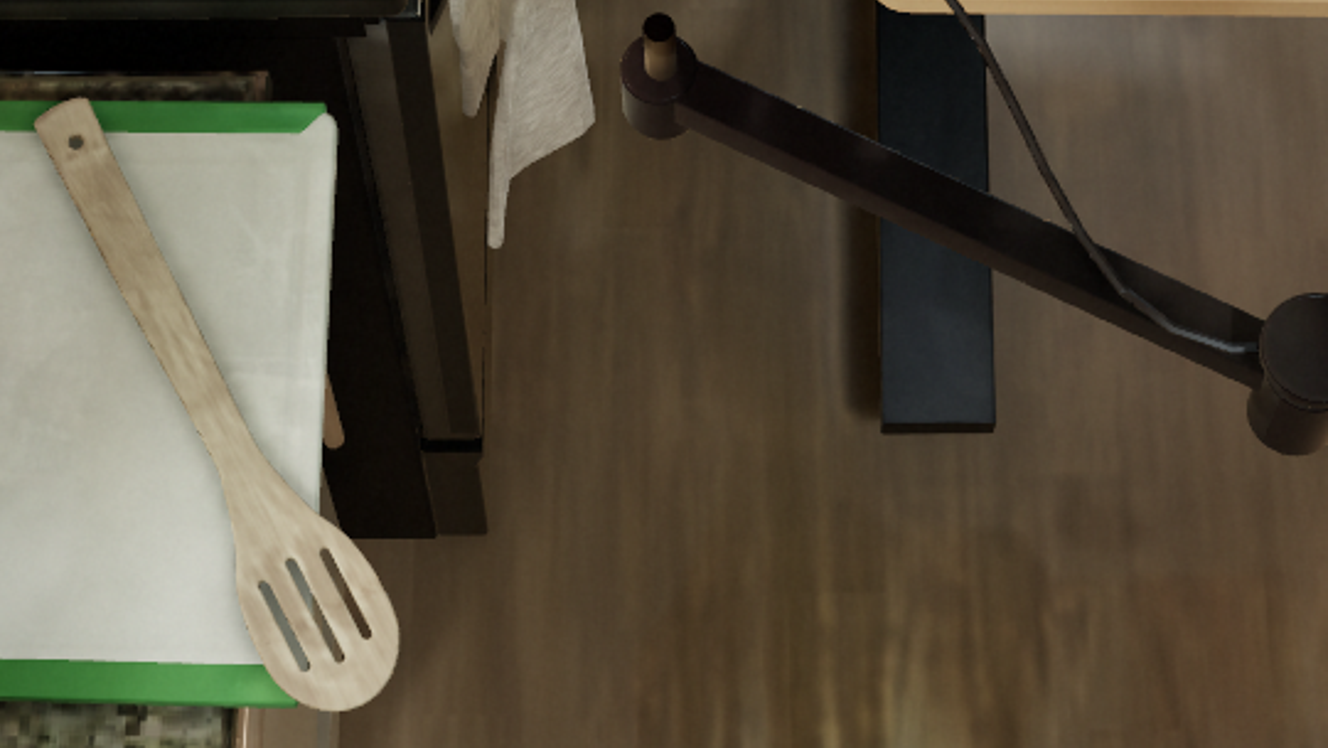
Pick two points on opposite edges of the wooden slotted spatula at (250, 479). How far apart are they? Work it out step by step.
Physical span ≈ 30.8 cm
Endpoints: (62, 103), (363, 705)
Span in the image = √((363 - 62)² + (705 - 103)²) = 673 px
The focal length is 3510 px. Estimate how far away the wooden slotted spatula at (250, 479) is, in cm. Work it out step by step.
Distance = focal length × physical span / span in the image = 3510 × 30.8 / 673 = 160.6 cm
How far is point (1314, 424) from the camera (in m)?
1.265
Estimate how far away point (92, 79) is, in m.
1.620
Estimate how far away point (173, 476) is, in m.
1.528
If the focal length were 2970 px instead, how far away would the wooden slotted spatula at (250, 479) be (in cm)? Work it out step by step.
Distance = focal length × physical span / span in the image = 2970 × 30.8 / 673 = 135.9 cm
